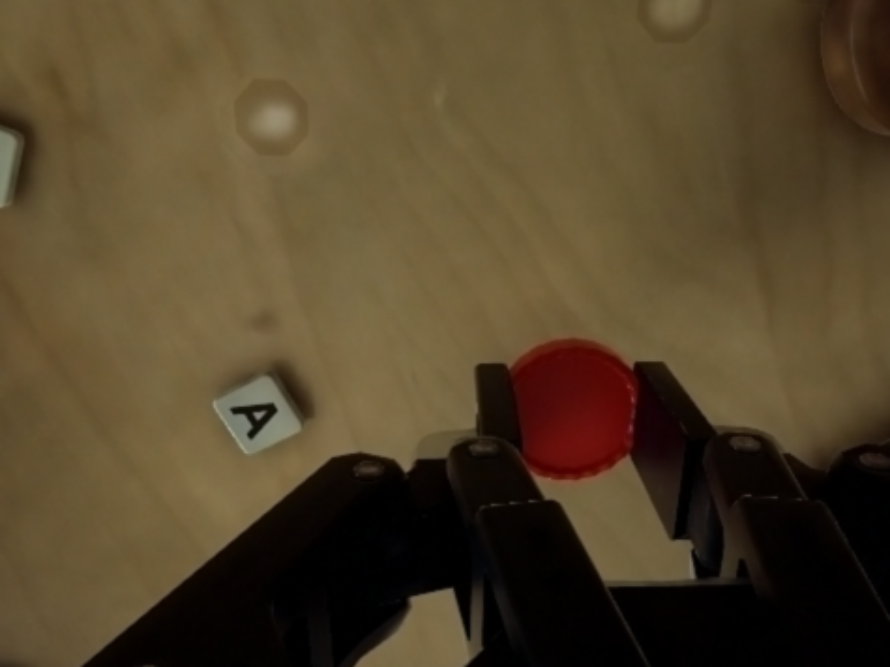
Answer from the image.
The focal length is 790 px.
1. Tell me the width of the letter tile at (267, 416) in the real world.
About 1.9 cm, judging by the image.
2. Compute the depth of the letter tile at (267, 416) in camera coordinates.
About 21.4 cm from the camera.
